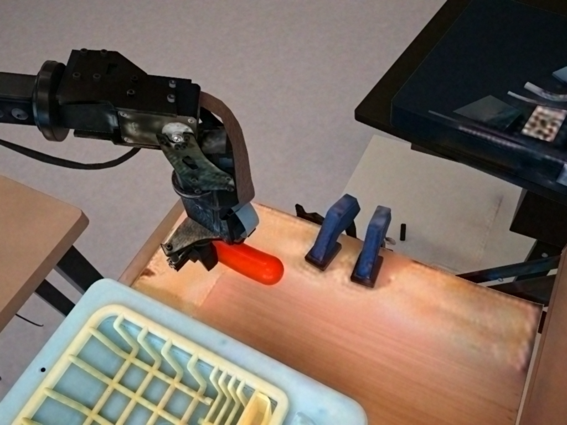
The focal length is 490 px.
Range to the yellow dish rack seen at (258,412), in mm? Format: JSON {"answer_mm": 383}
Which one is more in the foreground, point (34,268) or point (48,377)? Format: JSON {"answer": "point (48,377)"}
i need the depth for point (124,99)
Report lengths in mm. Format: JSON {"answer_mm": 291}
